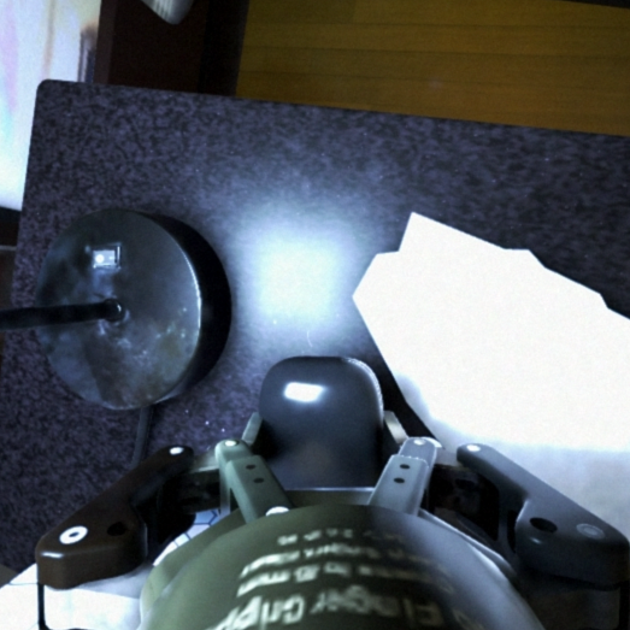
(1) Going 40 mm along the direction the fingers point: short of the table lamp seen at (131, 318) still?
Solution: No.
(2) wrist camera: gripper needs up or down to point at the table lamp seen at (131, 318)?
Solution: up
(3) Work out how far left or right the table lamp seen at (131, 318) is from the claw. I need it in millimeters. Number only. Positive means right.
Solution: -108
